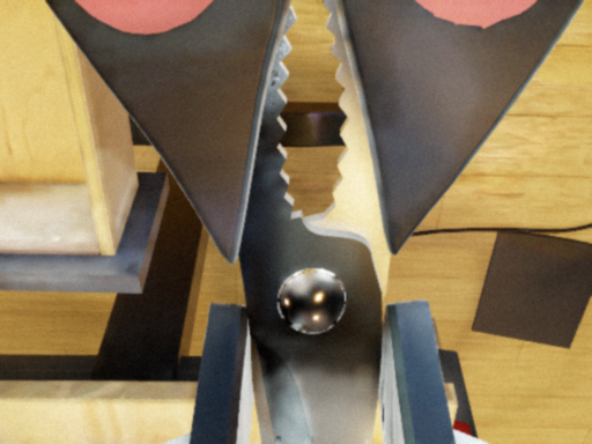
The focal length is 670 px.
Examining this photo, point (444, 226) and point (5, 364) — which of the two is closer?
point (5, 364)

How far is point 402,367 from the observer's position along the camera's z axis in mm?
105

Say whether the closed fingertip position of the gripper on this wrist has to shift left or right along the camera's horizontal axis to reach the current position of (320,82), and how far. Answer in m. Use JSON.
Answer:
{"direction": "right", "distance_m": 0.042}

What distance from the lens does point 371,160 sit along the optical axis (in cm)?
9.9

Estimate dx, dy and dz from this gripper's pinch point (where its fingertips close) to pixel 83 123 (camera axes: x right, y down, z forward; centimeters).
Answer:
(-15.9, -9.3, 36.6)

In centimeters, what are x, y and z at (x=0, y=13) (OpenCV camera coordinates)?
(-23.4, -16.5, 52.8)

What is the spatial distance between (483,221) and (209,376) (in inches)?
54.05

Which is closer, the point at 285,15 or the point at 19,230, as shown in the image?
the point at 285,15

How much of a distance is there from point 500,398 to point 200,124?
1.83 m

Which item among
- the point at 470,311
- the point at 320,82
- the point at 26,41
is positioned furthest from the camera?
the point at 470,311

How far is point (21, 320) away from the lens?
1.60 meters

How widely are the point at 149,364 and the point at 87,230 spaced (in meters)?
0.15

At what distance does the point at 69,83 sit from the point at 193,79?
41.8 centimetres

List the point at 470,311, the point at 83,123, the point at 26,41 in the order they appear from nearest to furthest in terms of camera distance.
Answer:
the point at 83,123 < the point at 26,41 < the point at 470,311

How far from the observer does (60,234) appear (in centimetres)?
56.6

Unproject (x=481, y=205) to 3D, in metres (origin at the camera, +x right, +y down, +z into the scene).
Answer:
(0.385, -0.035, 1.387)

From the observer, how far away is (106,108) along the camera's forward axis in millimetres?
531

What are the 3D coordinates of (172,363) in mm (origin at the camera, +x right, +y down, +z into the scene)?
(-119, 136, 643)

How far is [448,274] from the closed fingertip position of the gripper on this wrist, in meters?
1.43

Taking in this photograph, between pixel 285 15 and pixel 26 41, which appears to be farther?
pixel 26 41

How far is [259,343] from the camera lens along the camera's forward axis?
11.6cm

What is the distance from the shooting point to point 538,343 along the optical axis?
164.2cm

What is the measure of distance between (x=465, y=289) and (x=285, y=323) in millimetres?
1480

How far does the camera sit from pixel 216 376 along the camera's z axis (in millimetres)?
103

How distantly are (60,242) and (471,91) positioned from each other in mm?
522

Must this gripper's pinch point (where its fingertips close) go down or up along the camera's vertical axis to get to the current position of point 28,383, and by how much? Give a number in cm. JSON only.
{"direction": "down", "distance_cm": 12.9}

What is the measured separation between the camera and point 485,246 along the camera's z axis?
1.46 metres
